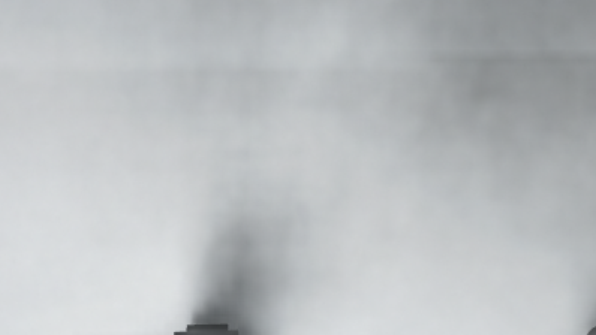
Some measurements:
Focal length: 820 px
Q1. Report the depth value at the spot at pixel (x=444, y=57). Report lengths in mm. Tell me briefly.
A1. Roughly 130 mm from the viewpoint.

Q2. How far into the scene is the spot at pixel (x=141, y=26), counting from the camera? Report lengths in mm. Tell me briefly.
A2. 125 mm from the camera.

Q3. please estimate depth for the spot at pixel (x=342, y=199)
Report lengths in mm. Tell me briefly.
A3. That's 130 mm.

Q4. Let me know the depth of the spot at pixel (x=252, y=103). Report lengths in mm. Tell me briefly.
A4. About 127 mm.

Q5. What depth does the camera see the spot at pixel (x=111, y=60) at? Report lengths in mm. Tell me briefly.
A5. Roughly 125 mm.

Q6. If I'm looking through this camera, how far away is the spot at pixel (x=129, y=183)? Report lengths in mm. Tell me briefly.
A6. 126 mm from the camera.

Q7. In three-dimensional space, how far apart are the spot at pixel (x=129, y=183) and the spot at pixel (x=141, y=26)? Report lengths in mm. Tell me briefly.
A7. Best guess: 24 mm.

